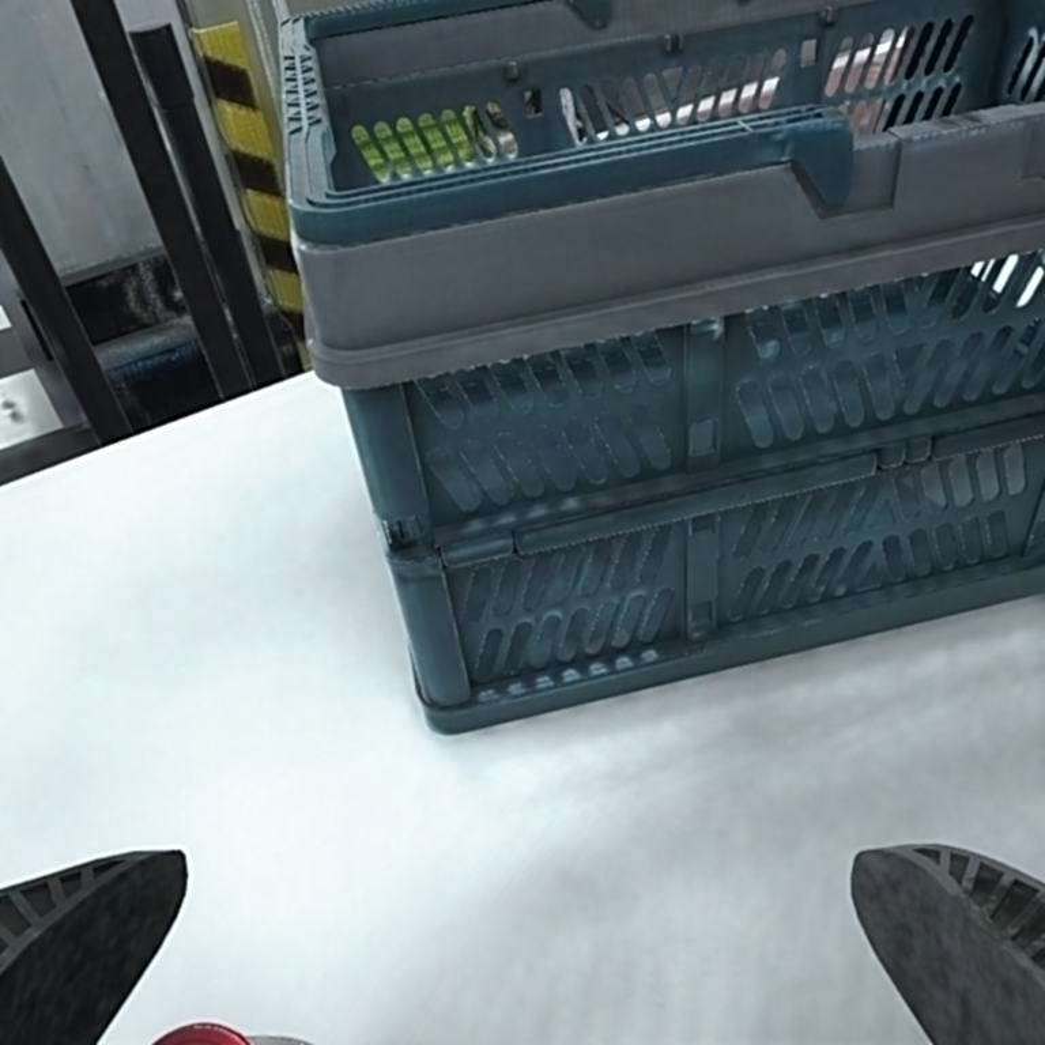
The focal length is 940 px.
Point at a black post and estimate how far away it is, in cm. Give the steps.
Location: (40, 271)
Endpoints: (32, 312), (67, 296)
Size in the image = √((67 − 32)² + (312 − 296)²) = 38 px
Physical size ≈ 6.1 cm
Depth = focal length × physical size / size in the image = 940 × 6.1 / 38 = 150.9 cm
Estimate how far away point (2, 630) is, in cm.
52.7
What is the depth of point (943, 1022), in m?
0.115
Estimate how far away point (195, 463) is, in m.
0.635
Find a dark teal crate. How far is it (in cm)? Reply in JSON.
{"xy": [651, 328], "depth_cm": 31.8}
